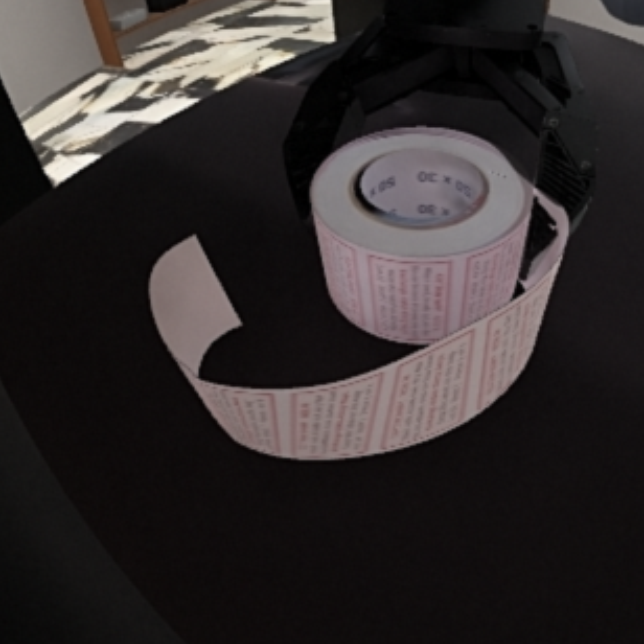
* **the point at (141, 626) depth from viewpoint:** 0.13 m
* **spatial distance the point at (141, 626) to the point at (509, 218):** 0.19 m
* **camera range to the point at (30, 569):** 0.10 m
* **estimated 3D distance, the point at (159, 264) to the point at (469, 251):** 0.11 m
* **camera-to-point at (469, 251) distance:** 0.15 m
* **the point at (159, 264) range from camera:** 0.17 m
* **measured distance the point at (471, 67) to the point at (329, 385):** 0.20 m
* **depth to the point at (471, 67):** 0.23 m
